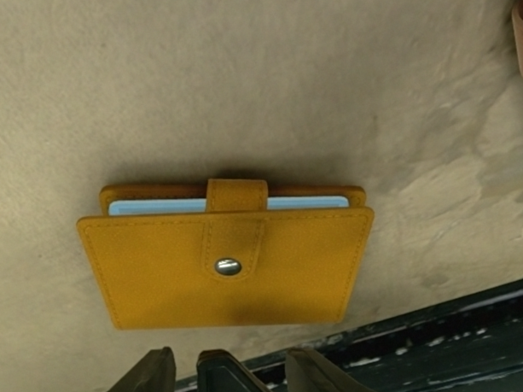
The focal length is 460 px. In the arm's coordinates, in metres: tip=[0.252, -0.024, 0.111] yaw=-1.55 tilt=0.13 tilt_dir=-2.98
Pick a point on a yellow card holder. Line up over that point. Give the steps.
Yellow card holder: pixel (270, 243)
Where the gripper would land: (226, 244)
Gap right in the image ≈ 0.016 m
Gap up in the image ≈ -0.003 m
Image right, in the arm's axes = (cos(yaw), sin(yaw)) = (cos(-1.55), sin(-1.55)) = (0.021, -1.000)
Image up, in the arm's axes = (-sin(yaw), cos(yaw)) = (1.000, 0.021)
Move = gap right × image right + gap up × image up = 0.016 × (0.021, -1.000) + (-0.003) × (1.000, 0.021) = (-0.003, -0.016) m
Goal = tip + move = (0.252, -0.024) + (-0.003, -0.016) = (0.249, -0.040) m
Distance to move = √((-0.003)² + (-0.016)²) = 0.016 m
Already lined up (within 0.02 m)? 0.016 < 0.02, so yes
